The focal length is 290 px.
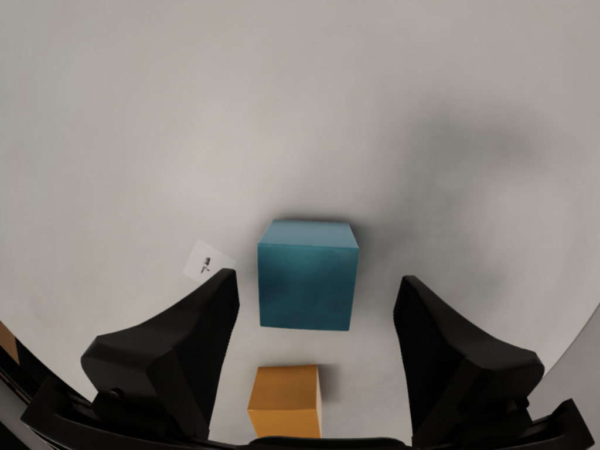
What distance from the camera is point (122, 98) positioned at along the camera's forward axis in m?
0.139

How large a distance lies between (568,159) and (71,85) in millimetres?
333

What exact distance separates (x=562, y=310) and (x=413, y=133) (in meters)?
0.193

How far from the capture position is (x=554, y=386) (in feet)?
0.536

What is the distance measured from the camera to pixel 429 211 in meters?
0.147

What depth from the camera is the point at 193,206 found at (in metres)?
0.154

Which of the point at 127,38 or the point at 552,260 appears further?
the point at 552,260

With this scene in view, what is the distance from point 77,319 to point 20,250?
0.275 ft

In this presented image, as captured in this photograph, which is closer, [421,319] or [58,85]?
[421,319]

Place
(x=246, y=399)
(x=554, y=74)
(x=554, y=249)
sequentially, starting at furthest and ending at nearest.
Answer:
(x=246, y=399) > (x=554, y=249) > (x=554, y=74)

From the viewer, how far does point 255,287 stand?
165mm

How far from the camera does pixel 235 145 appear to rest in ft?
0.473

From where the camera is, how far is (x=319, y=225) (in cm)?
14.3

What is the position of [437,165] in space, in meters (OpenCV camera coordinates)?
(0.073, -0.031, 0.141)

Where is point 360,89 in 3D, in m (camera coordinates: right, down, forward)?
(0.030, -0.067, 0.133)

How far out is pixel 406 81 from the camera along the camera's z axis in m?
0.130

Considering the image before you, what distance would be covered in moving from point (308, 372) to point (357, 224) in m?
0.099

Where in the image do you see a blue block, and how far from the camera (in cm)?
(302, 283), 11.8 cm
